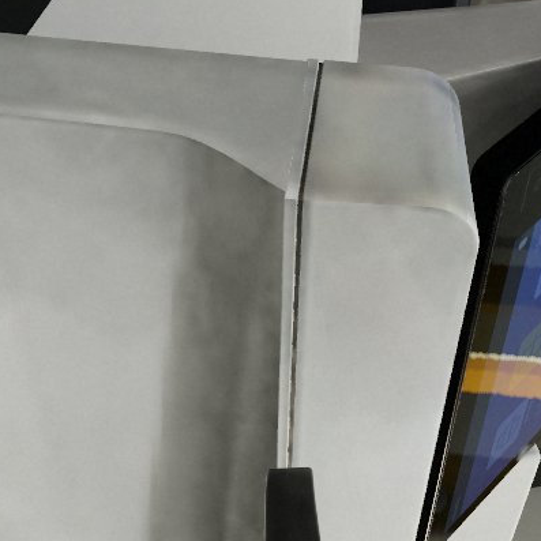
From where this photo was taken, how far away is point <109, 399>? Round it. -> About 0.24 metres
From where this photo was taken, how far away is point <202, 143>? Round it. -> About 0.17 metres
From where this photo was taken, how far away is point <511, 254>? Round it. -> About 0.41 metres
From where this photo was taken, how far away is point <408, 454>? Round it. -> About 0.21 metres
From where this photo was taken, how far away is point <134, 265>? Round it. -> About 0.20 metres
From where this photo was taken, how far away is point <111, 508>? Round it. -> About 0.28 metres
